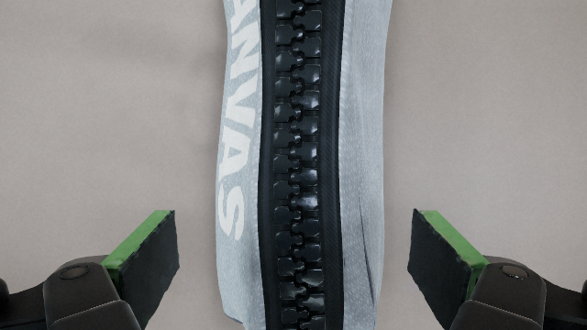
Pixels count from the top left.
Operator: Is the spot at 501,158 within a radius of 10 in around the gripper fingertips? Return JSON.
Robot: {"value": true}
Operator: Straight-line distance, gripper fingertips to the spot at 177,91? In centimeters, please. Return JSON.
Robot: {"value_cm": 11.8}
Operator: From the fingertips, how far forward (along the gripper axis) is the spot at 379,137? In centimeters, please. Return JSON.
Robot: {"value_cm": 4.0}
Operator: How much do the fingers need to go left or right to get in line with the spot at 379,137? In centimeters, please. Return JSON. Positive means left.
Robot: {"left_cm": -3.9}
